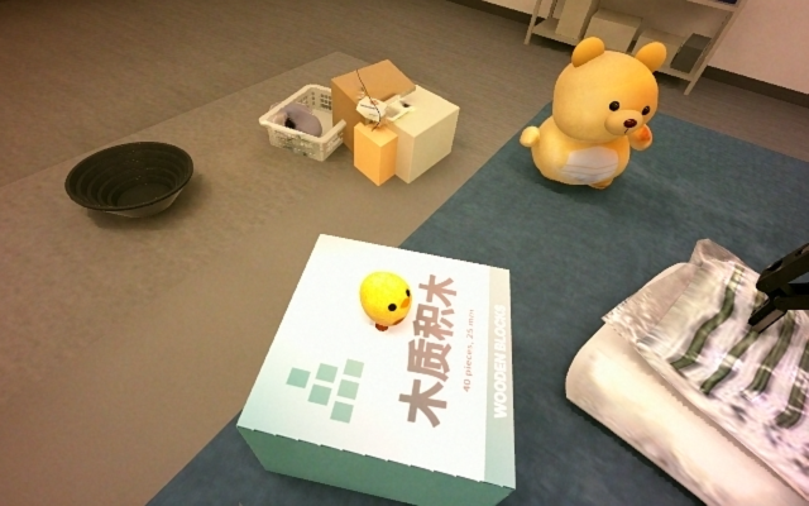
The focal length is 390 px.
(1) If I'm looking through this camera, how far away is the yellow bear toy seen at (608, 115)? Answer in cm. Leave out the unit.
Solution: 44.0
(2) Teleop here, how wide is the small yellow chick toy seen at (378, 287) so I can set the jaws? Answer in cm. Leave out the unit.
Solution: 3.4
